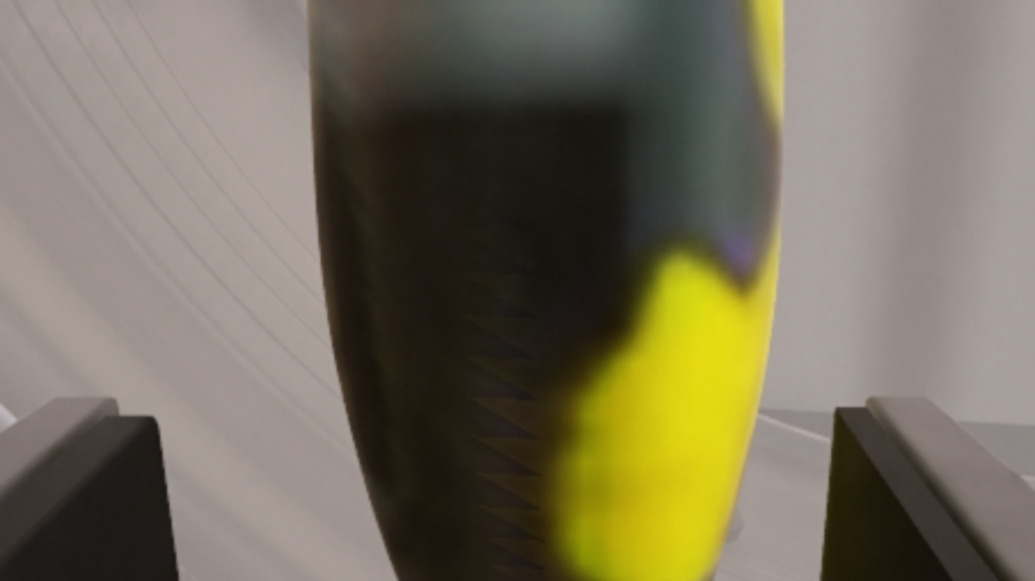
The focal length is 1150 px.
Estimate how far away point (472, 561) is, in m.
0.073
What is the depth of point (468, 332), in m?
0.066
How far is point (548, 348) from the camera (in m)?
0.065
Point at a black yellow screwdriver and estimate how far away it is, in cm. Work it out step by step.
Position in the image: (573, 419)
Opposite edges: (327, 312), (773, 312)
Apparent size = 773 - 327 = 446 px
Actual size ≈ 2.8 cm
Distance from the camera = focal length · actual size / apparent size = 1150 · 2.8 / 446 = 7.2 cm
